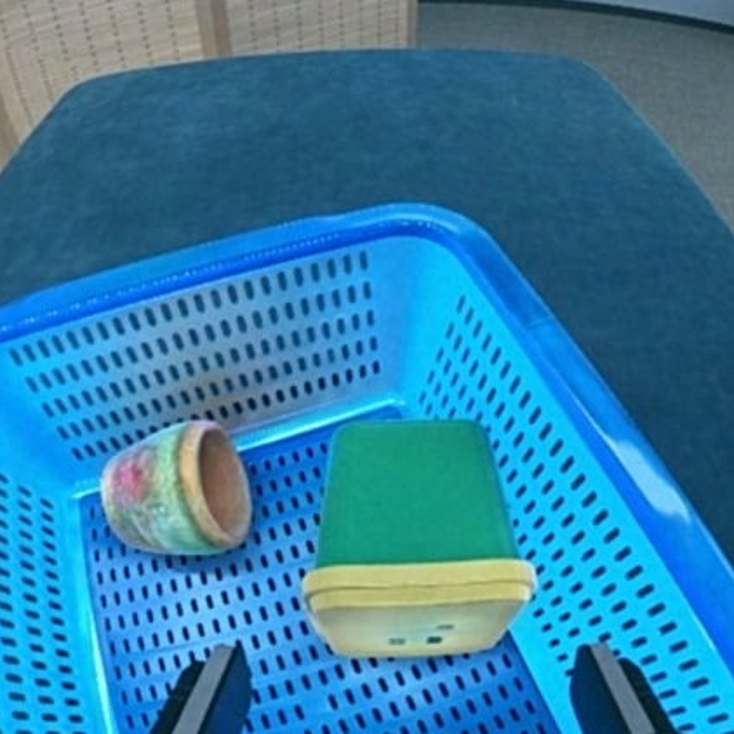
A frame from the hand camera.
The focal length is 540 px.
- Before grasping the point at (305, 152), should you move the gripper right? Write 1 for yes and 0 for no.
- 0
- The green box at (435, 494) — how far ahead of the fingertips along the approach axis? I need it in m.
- 0.047 meters
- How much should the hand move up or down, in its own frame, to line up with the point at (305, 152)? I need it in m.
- up by 0.205 meters
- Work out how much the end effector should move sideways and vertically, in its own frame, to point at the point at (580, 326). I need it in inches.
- right by 4.4 inches, then up by 2.6 inches
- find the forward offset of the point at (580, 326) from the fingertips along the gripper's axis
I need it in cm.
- 21.6 centimeters
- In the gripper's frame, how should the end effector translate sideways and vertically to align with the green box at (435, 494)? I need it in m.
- right by 0.008 meters, then up by 0.031 meters
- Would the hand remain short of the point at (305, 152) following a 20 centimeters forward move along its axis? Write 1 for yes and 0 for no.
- 1
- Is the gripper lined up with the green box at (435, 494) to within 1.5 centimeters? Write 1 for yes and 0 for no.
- 0
